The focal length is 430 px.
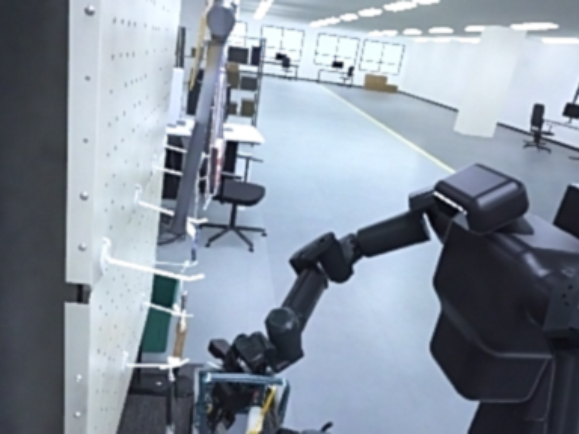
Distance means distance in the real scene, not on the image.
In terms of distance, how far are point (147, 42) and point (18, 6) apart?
20.5 centimetres

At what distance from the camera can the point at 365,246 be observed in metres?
1.138

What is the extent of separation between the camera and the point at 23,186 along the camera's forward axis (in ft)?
1.282

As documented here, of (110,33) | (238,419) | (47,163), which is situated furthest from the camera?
(238,419)

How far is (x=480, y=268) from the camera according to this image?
845 millimetres

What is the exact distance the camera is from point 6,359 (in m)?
0.382

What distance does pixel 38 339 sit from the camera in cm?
48.5

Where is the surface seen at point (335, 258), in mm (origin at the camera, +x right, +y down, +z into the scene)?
(118, 107, 1133)

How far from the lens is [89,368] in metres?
0.439

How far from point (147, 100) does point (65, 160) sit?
0.133 m

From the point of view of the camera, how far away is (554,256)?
0.769 meters

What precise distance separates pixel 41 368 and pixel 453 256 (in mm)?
776

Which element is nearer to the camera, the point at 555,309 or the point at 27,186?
the point at 27,186

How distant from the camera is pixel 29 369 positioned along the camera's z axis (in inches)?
18.00

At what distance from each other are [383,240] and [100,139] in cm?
86.4

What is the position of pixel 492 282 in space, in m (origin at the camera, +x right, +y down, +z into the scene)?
(0.366, 0.119, 0.810)

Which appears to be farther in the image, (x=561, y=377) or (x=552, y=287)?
(x=552, y=287)
